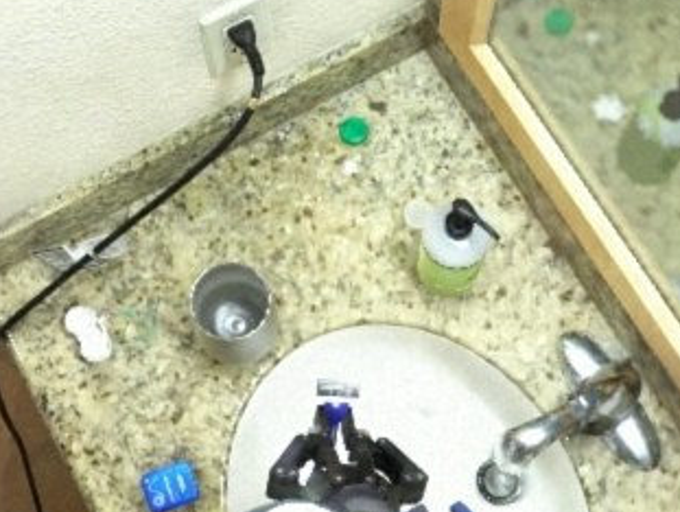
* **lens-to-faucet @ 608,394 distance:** 1.18 metres
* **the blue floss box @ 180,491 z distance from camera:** 1.28 metres
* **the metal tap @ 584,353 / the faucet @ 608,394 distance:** 0.14 metres
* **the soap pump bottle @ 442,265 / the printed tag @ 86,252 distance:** 0.36 metres
